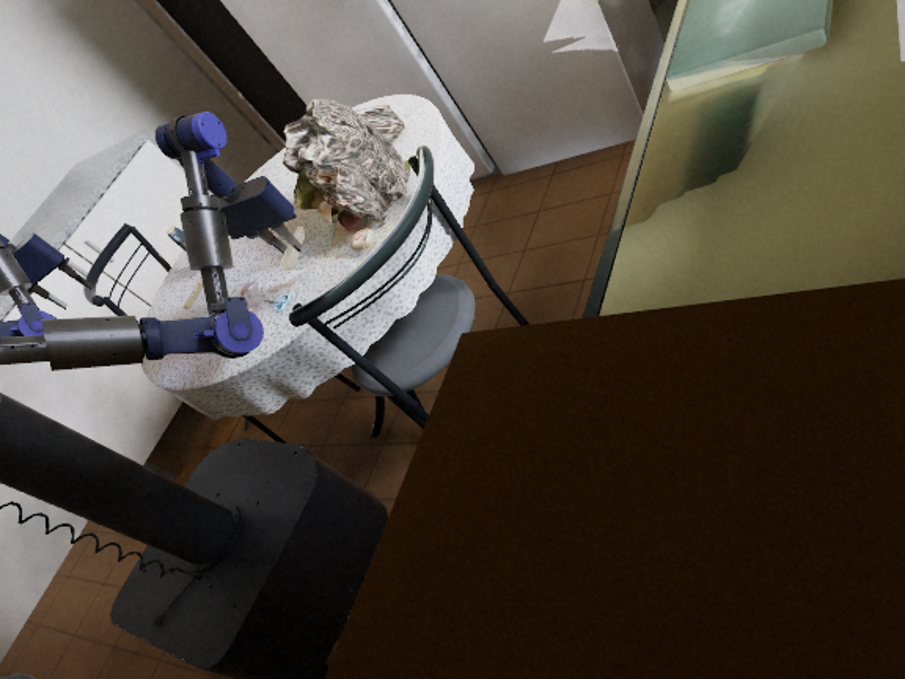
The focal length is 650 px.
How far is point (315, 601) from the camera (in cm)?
164.7
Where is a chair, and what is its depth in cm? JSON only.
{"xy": [431, 349], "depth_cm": 156.6}
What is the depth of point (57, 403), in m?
2.373
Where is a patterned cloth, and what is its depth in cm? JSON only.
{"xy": [344, 153], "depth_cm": 137.8}
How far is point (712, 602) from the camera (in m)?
0.549
